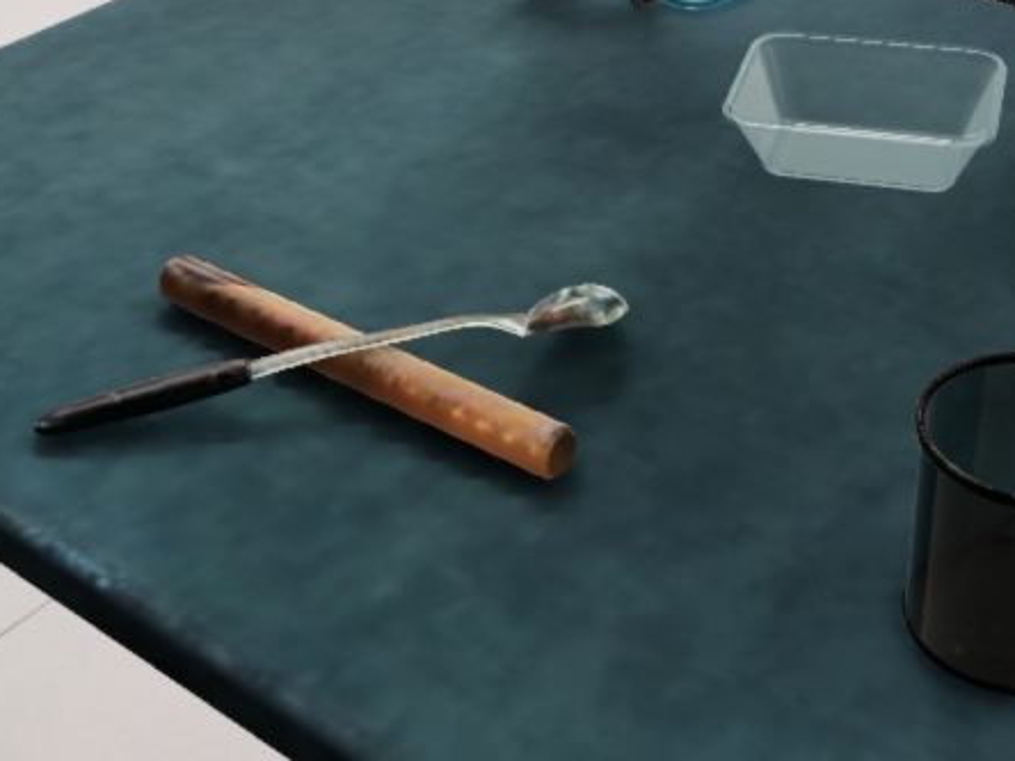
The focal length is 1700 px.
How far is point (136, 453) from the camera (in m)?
0.751
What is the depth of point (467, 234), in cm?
89.8
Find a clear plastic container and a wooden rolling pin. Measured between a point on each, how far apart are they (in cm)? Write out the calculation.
Clear plastic container: pixel (954, 94), depth ≈ 96.4 cm
Wooden rolling pin: pixel (401, 380), depth ≈ 75.4 cm
Difference in the image plane ≈ 32.6 cm
Depth difference = 96.4 - 75.4 = 21.0 cm
Total distance = √(difference in the image plane² + depth difference²) = √(32.6² + 21.0²) = 38.8 cm
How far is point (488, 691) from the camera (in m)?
0.628
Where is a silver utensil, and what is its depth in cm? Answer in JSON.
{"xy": [561, 309], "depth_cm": 77.3}
